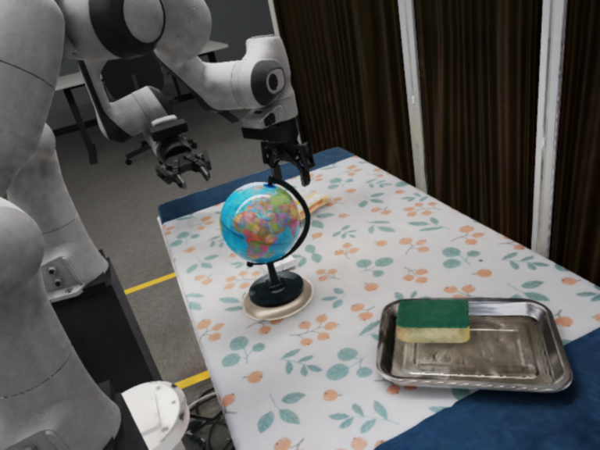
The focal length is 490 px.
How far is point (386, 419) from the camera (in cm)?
64.7
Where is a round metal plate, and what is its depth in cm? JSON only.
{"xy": [273, 313], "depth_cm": 87.6}
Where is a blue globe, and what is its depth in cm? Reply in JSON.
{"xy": [273, 230], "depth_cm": 79.7}
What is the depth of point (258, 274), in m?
1.013
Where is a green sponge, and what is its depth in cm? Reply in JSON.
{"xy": [419, 326], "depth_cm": 74.1}
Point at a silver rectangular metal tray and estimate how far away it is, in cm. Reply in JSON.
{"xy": [508, 346], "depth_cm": 71.4}
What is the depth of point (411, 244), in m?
1.004
